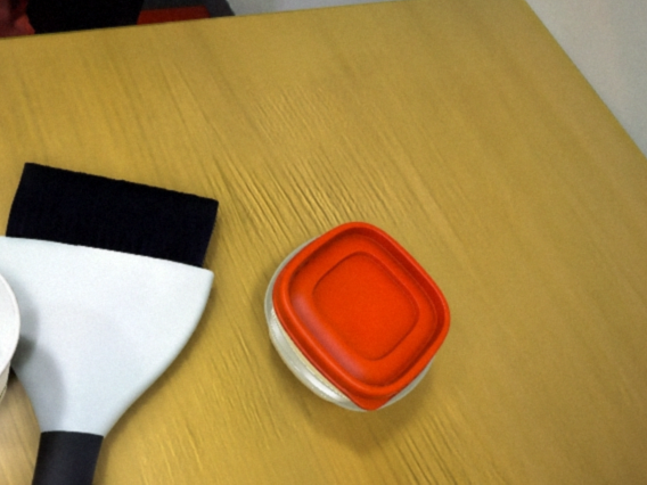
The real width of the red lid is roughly 11.3 cm.
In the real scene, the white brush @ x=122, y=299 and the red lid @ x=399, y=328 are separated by 18.8 cm, point to point.
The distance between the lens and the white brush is 38.4 cm.
